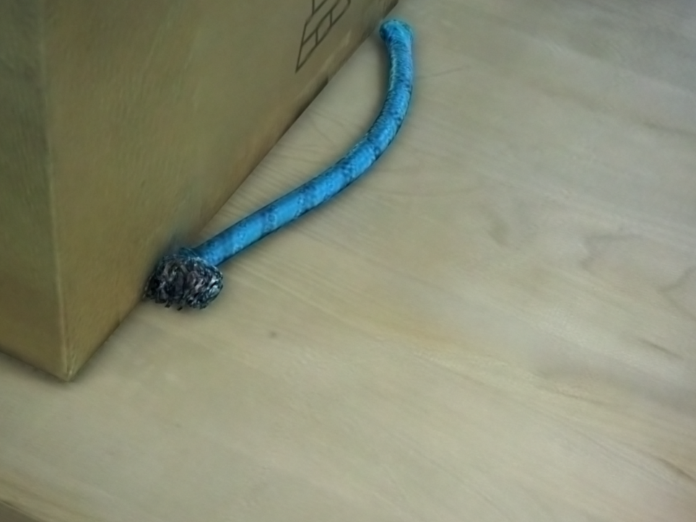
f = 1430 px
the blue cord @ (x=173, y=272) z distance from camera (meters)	0.625
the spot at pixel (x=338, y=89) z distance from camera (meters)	0.750
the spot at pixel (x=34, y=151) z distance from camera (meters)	0.507
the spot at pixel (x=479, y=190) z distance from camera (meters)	0.703
